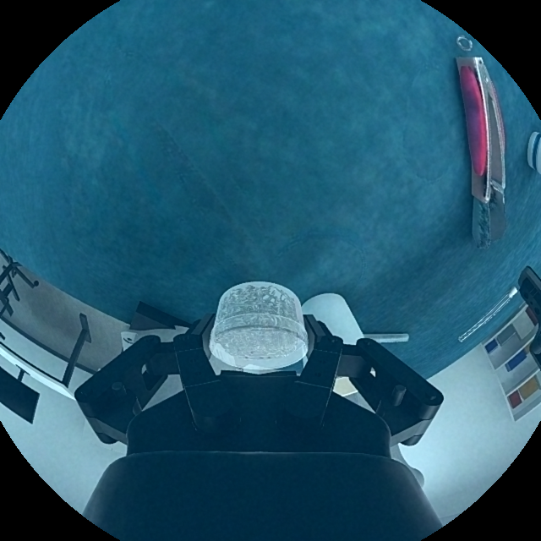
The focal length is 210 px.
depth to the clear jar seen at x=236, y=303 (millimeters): 121
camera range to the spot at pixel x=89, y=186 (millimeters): 118
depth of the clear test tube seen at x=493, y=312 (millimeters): 319
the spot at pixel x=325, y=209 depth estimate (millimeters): 155
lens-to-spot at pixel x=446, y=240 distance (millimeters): 181
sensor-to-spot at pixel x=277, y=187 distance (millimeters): 141
